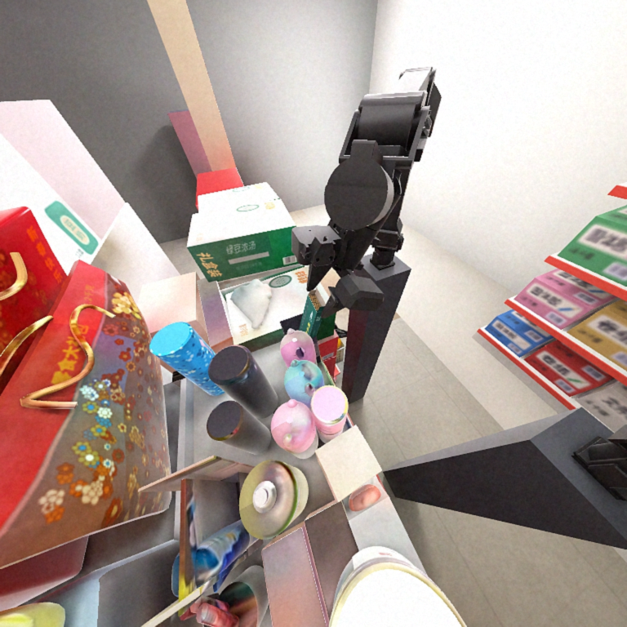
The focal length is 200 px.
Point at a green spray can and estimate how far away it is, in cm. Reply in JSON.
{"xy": [264, 496], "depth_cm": 20.0}
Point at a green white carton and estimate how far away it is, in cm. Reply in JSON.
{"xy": [209, 241], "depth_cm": 51.7}
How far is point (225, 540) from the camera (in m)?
0.21
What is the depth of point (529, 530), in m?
1.16
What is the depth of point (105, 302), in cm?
33.3
